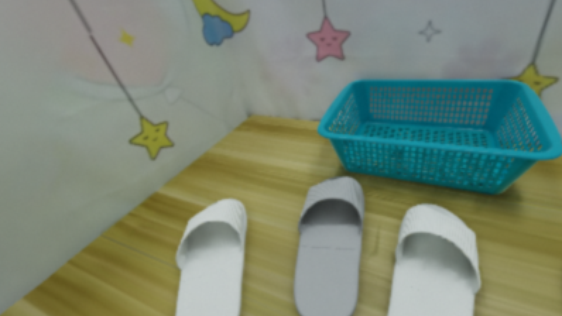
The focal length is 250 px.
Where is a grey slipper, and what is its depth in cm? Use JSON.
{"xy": [335, 205], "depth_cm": 41.9}
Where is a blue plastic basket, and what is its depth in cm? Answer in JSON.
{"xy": [483, 133], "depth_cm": 52.1}
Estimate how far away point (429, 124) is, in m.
0.569
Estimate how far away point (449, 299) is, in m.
0.285
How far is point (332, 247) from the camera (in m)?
0.356
